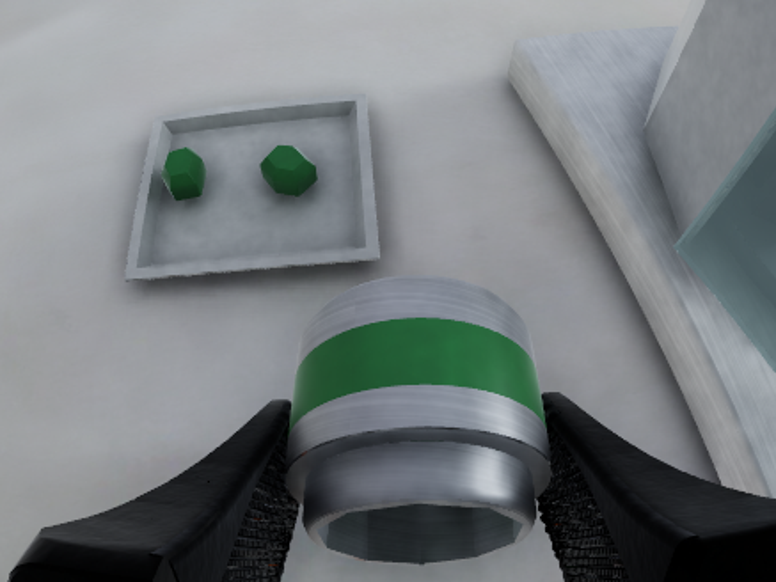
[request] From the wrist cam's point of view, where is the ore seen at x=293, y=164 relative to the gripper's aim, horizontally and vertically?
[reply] Roughly 1.5 inches to the left and 2.0 inches up.
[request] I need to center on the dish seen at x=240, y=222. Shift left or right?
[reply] The dish? left.
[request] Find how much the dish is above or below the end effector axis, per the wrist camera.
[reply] Go 1.3 inches up.
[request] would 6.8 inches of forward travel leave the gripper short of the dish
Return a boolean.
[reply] False
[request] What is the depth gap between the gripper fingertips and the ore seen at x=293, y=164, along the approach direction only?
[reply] Close to 3.1 inches.
